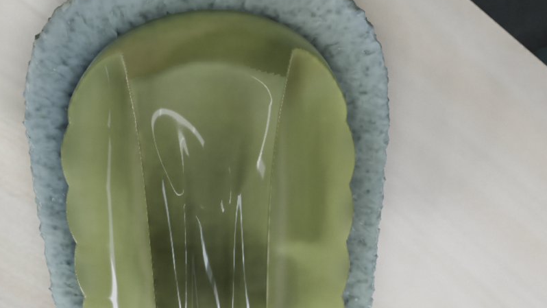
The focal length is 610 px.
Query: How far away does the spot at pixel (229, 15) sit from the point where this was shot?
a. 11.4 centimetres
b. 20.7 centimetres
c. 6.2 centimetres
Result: a. 11.4 centimetres
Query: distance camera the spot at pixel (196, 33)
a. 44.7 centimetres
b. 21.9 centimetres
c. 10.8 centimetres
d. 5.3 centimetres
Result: c. 10.8 centimetres
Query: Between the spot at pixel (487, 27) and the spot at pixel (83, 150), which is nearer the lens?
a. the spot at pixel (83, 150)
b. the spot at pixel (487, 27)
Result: a. the spot at pixel (83, 150)
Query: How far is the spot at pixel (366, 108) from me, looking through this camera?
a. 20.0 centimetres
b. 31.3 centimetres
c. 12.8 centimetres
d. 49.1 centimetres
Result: c. 12.8 centimetres
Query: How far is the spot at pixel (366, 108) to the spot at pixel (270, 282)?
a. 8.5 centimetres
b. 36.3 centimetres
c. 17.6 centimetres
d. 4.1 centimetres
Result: d. 4.1 centimetres
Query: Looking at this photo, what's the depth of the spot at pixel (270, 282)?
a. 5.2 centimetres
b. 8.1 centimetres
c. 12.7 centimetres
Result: c. 12.7 centimetres
